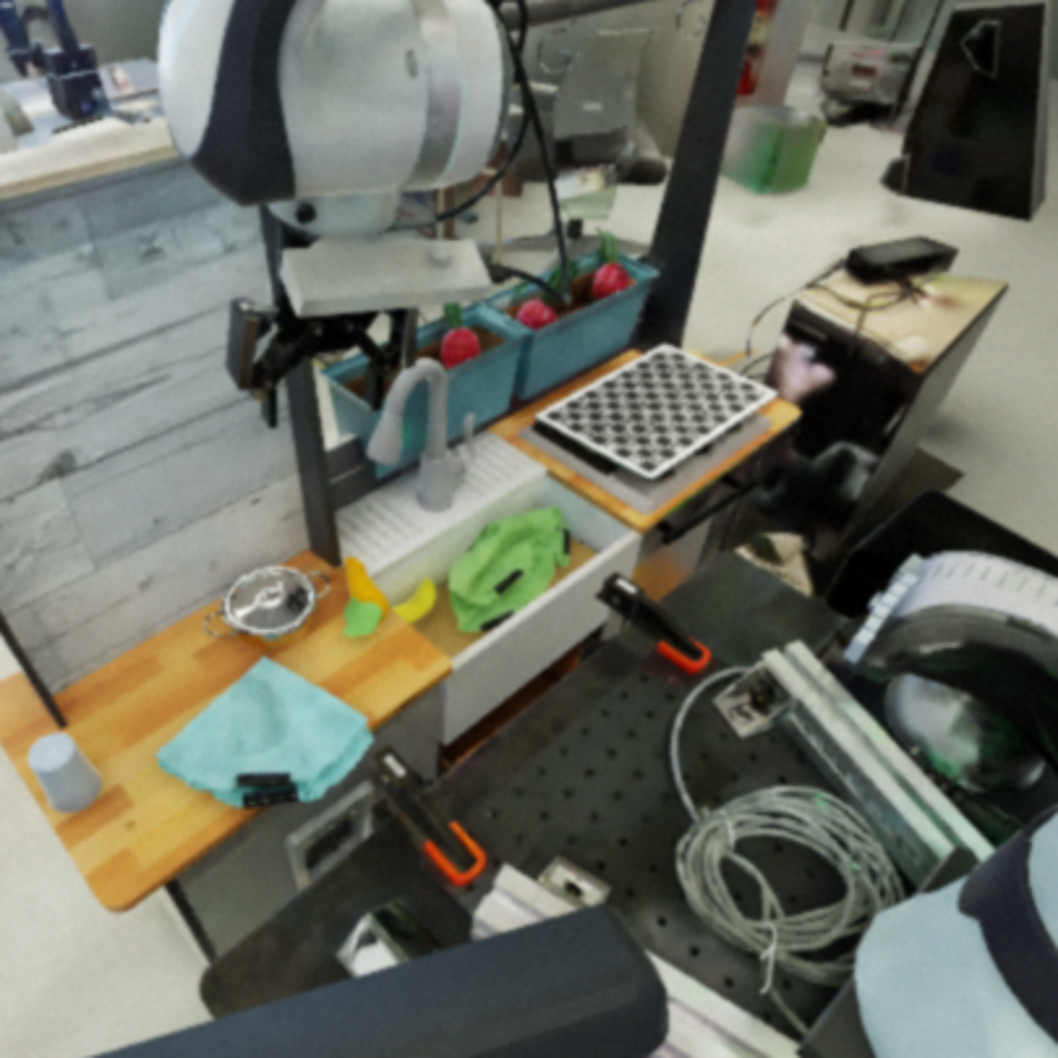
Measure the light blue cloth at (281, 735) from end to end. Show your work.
True size ≈ 14.6 cm
Endpoints: (214, 798), (329, 693)
Size in pixels = √((329 - 214)² + (798 - 693)²) = 156 px
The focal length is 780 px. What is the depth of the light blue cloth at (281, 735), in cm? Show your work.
Distance from the camera = focal length × true size / size in pixels = 780 × 14.6 / 156 = 73.0 cm
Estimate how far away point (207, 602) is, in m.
0.880
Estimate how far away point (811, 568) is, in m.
1.748
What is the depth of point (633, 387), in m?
1.133
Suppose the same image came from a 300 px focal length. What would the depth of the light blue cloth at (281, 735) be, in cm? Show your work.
Distance from the camera = focal length × true size / size in pixels = 300 × 14.6 / 156 = 28.1 cm
